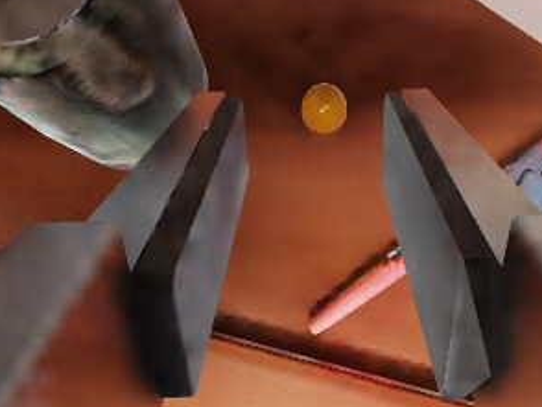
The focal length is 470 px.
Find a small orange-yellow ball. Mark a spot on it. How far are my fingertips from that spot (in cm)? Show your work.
Where the fingertips would meet: at (313, 136), depth: about 7.7 cm
Small orange-yellow ball: at (330, 107), depth: about 10.5 cm
Forward = object depth - fingertip depth = 10.5 - 7.7 = 2.8 cm
Right of the fingertips: about 0.4 cm
Down from the fingertips: about -0.8 cm
Straight-line distance = sqrt(forward^2 + right^2 + down^2) = sqrt(2.8^2 + 0.4^2 + (-0.8)^2) = 2.9 cm
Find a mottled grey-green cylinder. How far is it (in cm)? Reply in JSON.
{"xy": [118, 74], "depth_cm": 7.4}
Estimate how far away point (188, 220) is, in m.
0.04
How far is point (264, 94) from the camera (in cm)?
11.8
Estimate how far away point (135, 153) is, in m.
0.10
